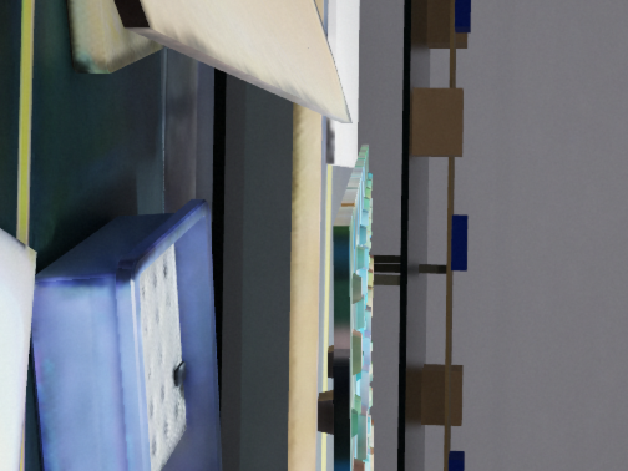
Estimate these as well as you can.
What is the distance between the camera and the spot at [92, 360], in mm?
~642 millimetres
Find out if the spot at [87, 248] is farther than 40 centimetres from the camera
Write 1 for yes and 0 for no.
1
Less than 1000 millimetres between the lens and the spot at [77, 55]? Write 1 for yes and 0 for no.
1
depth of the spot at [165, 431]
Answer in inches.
~30.0 inches
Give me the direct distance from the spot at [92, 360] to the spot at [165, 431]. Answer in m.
~0.140 metres
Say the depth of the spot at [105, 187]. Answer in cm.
~76.6 centimetres
